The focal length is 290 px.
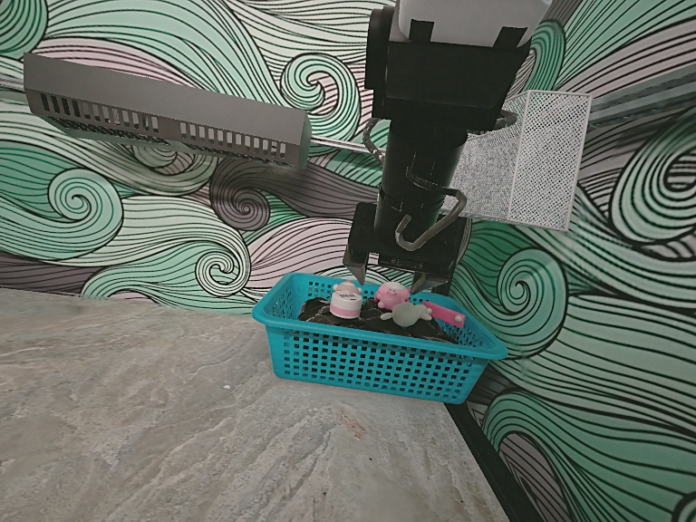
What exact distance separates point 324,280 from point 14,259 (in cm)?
62.7

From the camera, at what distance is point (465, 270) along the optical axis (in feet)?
1.953

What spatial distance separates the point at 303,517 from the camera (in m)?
0.250

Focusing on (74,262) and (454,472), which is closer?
(454,472)

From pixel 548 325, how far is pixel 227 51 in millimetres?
699

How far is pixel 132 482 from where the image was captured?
0.836ft

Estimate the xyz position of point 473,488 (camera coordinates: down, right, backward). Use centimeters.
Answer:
(23.5, 13.0, -30.4)

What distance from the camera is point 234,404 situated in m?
0.364

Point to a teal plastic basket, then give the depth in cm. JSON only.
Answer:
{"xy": [290, 302], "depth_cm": 56.6}

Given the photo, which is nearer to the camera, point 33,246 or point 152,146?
point 152,146

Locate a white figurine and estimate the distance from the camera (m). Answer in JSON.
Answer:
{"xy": [407, 310], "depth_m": 0.425}

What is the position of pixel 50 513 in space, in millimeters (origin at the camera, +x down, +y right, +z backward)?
(191, -226, -223)

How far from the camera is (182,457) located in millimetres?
285

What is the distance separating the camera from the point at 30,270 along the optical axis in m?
0.601

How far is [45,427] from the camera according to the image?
0.960ft

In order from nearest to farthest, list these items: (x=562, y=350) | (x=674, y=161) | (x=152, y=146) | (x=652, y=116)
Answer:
(x=674, y=161)
(x=652, y=116)
(x=562, y=350)
(x=152, y=146)

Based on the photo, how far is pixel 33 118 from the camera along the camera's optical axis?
55.3 centimetres

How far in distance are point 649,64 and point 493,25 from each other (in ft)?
1.025

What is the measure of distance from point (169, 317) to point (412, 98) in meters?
0.570
